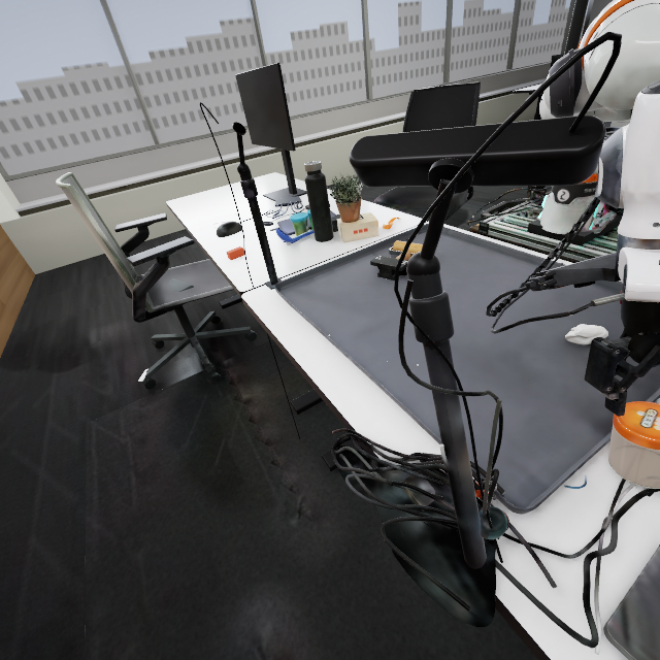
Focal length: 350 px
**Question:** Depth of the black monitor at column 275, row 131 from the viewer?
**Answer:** Around 1.66 m.

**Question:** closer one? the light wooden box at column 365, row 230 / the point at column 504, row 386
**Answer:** Closer: the point at column 504, row 386

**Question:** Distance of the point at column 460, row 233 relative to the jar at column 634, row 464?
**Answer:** It's about 0.84 m.

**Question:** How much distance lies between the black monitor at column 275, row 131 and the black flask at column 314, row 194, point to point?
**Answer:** It comes to 0.69 m.

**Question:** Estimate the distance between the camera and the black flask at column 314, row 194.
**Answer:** Roughly 1.20 m from the viewpoint.

